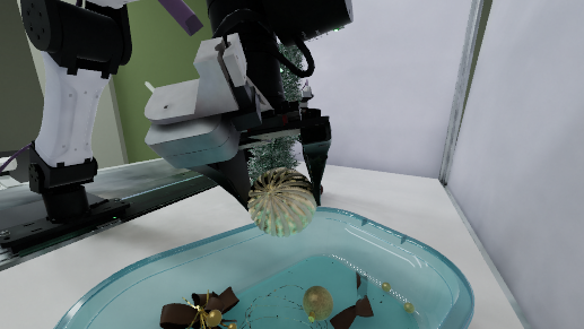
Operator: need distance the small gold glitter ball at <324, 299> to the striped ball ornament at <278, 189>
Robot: 15.2 cm
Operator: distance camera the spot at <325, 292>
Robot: 26.2 cm
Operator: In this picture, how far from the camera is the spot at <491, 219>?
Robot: 47.0 cm
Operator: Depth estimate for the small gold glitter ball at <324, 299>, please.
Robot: 25.4 cm
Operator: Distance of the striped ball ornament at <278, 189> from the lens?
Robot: 21.4 cm
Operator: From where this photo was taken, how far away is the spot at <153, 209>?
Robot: 55.6 cm
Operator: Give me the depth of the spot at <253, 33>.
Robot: 18.3 cm
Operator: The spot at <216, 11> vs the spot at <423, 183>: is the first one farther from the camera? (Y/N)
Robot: N
